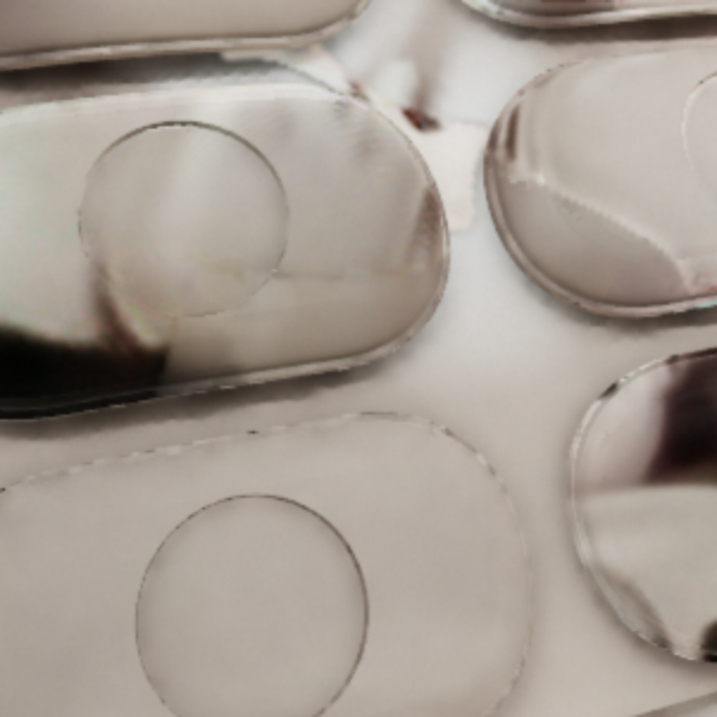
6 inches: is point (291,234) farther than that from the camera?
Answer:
yep
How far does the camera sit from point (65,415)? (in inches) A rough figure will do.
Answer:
11 inches
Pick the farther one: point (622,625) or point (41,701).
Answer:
point (622,625)
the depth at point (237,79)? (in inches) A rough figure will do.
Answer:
13 inches
